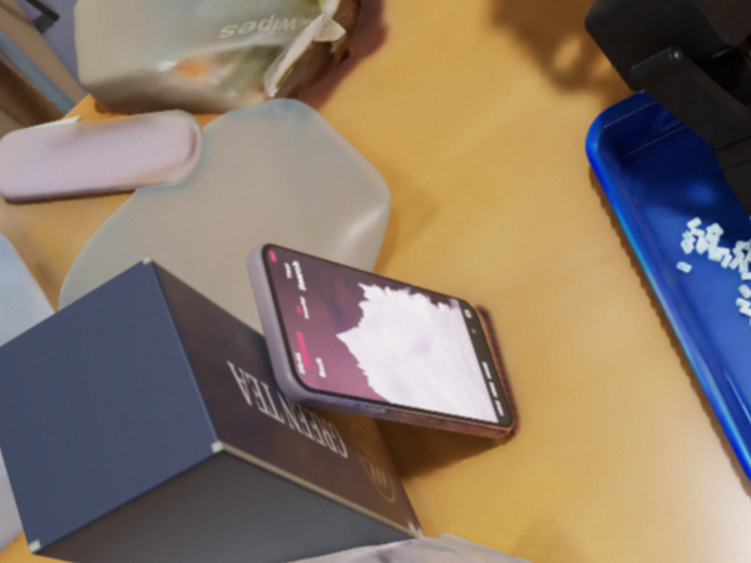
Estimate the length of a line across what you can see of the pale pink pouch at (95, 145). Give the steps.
Actual size: about 4.7 cm
Edge pixels: (92, 120), (101, 191)
Size in the image = sqrt((101 - 92)^2 + (191 - 120)^2) = 72 px
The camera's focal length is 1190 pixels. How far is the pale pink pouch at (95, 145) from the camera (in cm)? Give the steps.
Depth = focal length * actual size / size in the image = 1190 * 4.7 / 72 = 77.7 cm
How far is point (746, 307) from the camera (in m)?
0.567
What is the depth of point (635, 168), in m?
0.613
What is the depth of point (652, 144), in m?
0.613
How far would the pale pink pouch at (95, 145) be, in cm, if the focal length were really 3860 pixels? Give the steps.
Depth = focal length * actual size / size in the image = 3860 * 4.7 / 72 = 252.0 cm
